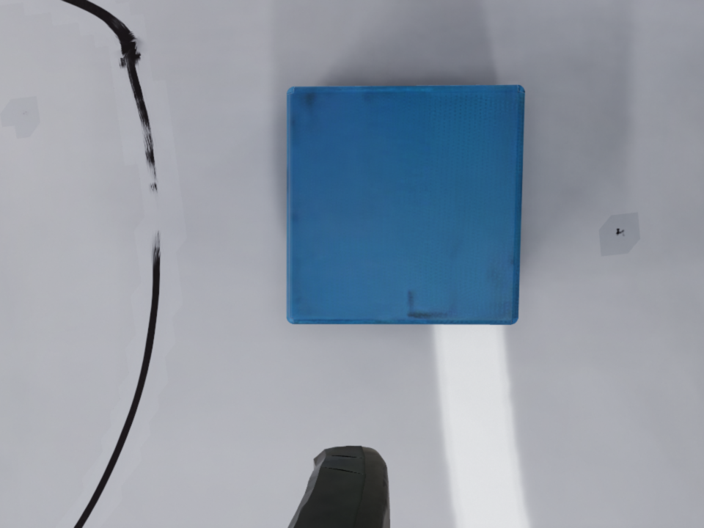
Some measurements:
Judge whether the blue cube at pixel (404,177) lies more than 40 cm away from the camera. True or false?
False.
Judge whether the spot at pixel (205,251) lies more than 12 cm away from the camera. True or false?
True.
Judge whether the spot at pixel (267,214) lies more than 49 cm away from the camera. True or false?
False.
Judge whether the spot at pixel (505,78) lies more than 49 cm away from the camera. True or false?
False.
